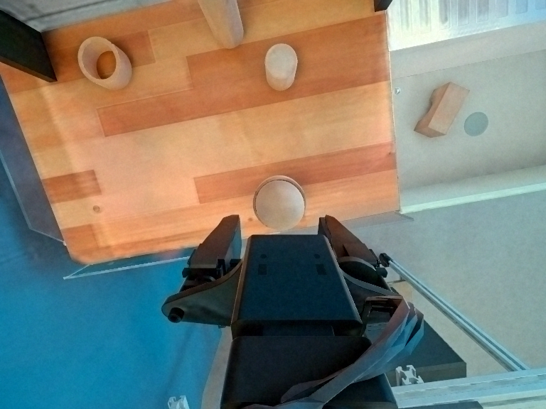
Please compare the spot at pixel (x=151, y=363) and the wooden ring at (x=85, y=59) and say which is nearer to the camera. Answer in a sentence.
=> Of the spot at pixel (x=151, y=363) and the wooden ring at (x=85, y=59), the camera is closer to the wooden ring at (x=85, y=59).
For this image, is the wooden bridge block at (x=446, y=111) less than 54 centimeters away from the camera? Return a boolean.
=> true
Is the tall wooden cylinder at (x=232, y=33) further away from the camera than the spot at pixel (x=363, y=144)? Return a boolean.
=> false
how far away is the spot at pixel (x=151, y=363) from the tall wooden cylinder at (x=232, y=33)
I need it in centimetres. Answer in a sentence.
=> Measured point to point, the tall wooden cylinder at (x=232, y=33) and the spot at pixel (x=151, y=363) are 59.3 centimeters apart.
